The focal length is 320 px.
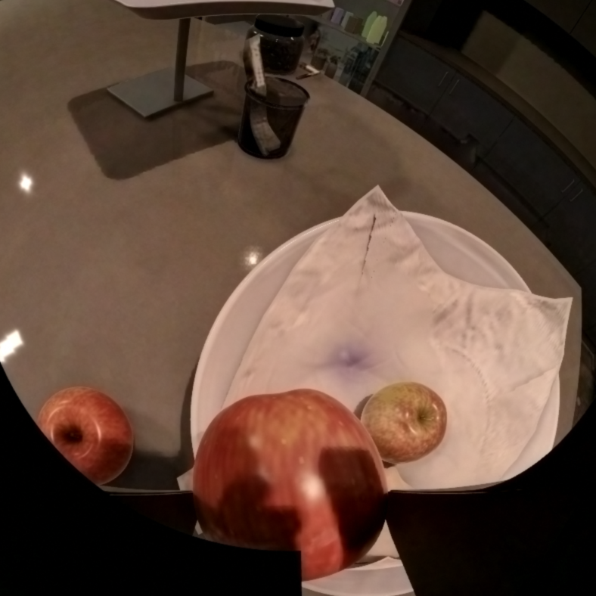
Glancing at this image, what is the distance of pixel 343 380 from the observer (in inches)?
12.59

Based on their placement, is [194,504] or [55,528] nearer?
[55,528]

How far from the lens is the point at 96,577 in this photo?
1.4cm

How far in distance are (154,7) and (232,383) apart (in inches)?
12.14

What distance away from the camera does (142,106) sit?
1.479ft

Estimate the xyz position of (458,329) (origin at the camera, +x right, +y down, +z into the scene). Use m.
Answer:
(0.160, 0.033, 0.296)

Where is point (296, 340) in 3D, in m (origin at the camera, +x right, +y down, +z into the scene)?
(-0.002, 0.038, 0.288)

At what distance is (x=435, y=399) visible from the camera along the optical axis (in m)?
0.256

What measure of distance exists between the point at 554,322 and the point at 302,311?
23.9cm

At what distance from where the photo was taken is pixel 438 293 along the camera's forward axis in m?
0.293

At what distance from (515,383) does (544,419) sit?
48 millimetres

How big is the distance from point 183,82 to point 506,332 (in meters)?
0.597

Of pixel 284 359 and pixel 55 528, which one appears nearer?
pixel 55 528

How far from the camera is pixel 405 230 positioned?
26.4cm

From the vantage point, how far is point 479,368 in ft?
0.940

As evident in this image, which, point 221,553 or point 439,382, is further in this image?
point 439,382

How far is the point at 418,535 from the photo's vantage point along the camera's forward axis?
0.074m
